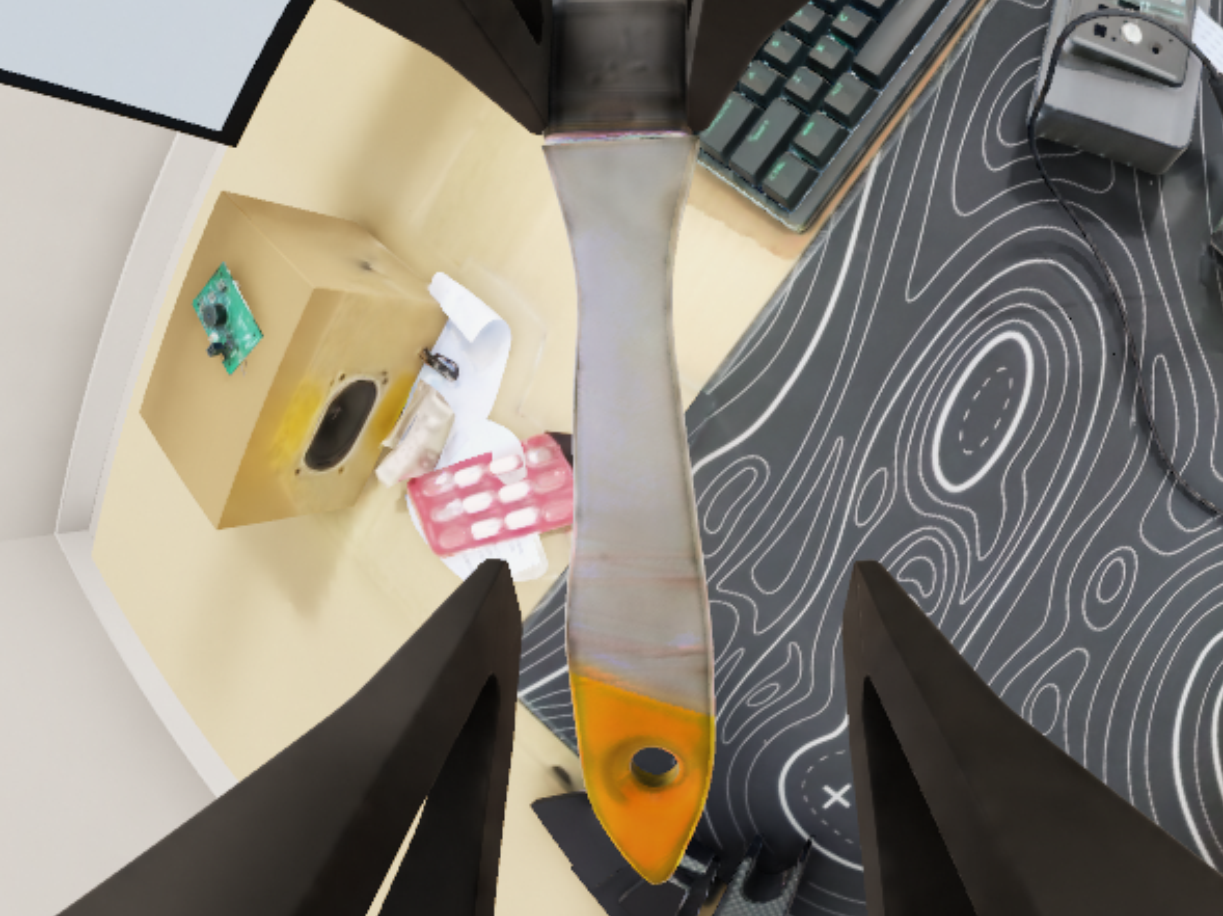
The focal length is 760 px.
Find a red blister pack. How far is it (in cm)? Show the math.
Position in the image: (455, 509)
Edge pixels: (478, 454), (509, 542)
Apparent size = sqrt((509 - 478)**2 + (542 - 454)**2) = 93 px
Real size ~ 5.2 cm
Distance = focal length * real size / apparent size = 760 * 5.2 / 93 = 42.5 cm
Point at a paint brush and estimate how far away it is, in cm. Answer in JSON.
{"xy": [621, 499], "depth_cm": 10.8}
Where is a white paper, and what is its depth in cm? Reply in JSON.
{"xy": [476, 360], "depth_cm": 41.9}
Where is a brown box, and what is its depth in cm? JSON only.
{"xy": [310, 306], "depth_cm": 32.4}
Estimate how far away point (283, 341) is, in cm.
32.5
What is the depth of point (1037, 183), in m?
0.320
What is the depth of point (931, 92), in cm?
33.7
